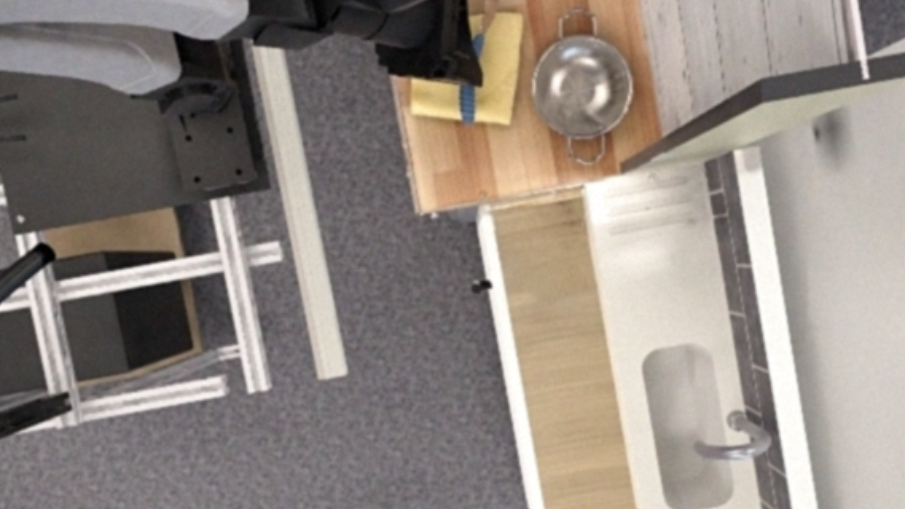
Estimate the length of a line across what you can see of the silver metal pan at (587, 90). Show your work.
True size ~ 9.6 cm
Edges: (537, 63), (627, 108)
Size in pixels = sqrt((627 - 537)**2 + (108 - 63)**2) = 101 px
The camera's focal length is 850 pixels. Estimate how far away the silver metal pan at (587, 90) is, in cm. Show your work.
Distance from the camera = focal length * true size / size in pixels = 850 * 9.6 / 101 = 80.8 cm
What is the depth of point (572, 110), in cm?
84.2
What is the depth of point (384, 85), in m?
1.430
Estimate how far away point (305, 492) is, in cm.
146.5
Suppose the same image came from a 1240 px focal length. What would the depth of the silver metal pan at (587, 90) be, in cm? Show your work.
Distance from the camera = focal length * true size / size in pixels = 1240 * 9.6 / 101 = 117.9 cm
